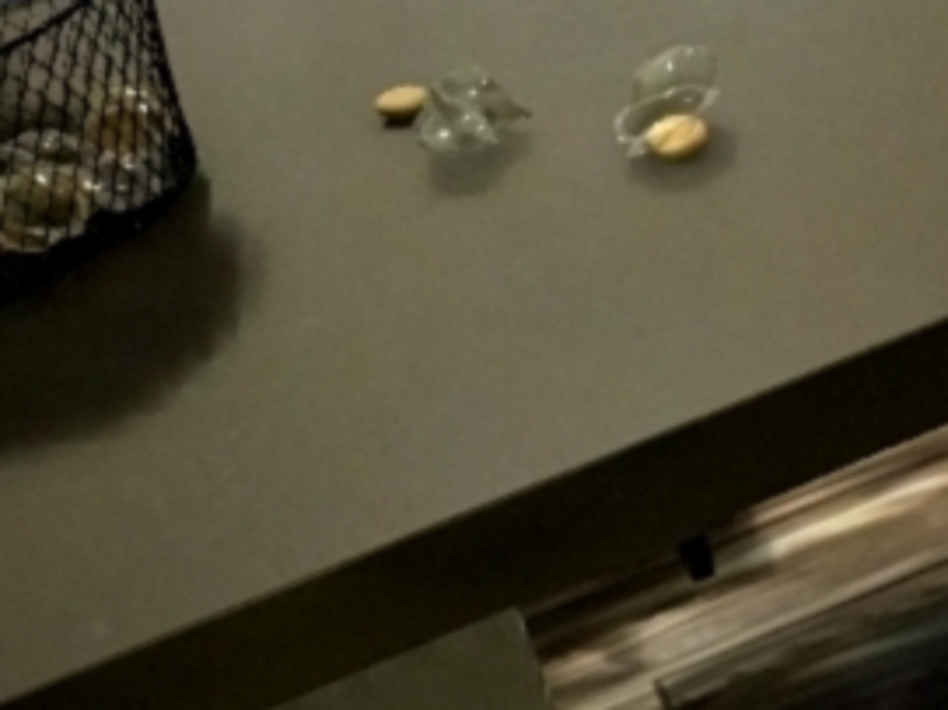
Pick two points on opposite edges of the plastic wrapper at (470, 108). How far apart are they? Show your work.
Real size: about 4.3 cm
Opposite edges: (412, 128), (510, 96)
Size in pixels = sqrt((510 - 412)^2 + (128 - 96)^2) = 103 px
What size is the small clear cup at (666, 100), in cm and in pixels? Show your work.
Real size: about 5.0 cm
Opposite edges: (635, 156), (700, 42)
Size in pixels = sqrt((700 - 635)^2 + (156 - 42)^2) = 131 px
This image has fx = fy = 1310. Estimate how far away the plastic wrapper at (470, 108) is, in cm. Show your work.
Depth = focal length * real size / size in pixels = 1310 * 4.3 / 103 = 54.7 cm
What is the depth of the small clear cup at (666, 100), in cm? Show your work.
Depth = focal length * real size / size in pixels = 1310 * 5.0 / 131 = 50.0 cm
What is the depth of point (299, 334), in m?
0.47
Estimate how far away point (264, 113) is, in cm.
63.1
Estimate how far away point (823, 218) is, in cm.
45.7
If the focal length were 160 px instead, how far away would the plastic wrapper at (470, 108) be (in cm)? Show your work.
Depth = focal length * real size / size in pixels = 160 * 4.3 / 103 = 6.7 cm
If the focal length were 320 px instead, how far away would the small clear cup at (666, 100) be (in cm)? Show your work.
Depth = focal length * real size / size in pixels = 320 * 5.0 / 131 = 12.2 cm
